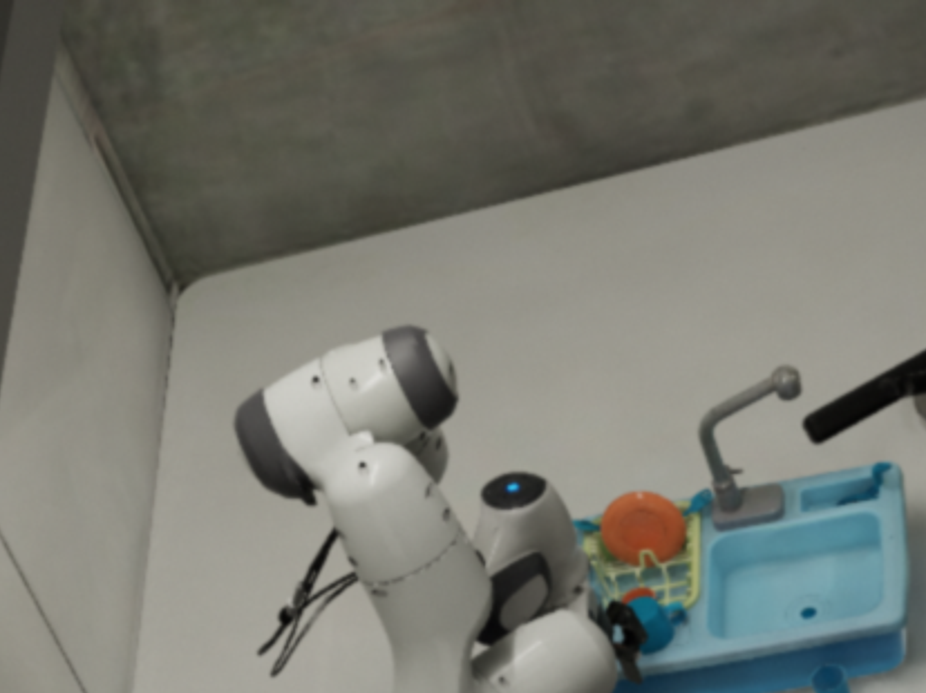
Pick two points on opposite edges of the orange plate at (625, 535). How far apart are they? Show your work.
Physical span ~ 9.7 cm
Edges: (601, 529), (686, 529)
Span in pixels = 686 - 601 = 85 px
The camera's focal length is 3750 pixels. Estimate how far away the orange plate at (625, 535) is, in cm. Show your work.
Depth = focal length * physical span / span in pixels = 3750 * 9.7 / 85 = 427.9 cm
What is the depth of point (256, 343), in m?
5.024
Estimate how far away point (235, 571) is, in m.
4.693
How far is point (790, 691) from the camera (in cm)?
421.2
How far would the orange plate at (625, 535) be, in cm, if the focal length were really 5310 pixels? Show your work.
Depth = focal length * physical span / span in pixels = 5310 * 9.7 / 85 = 606.0 cm
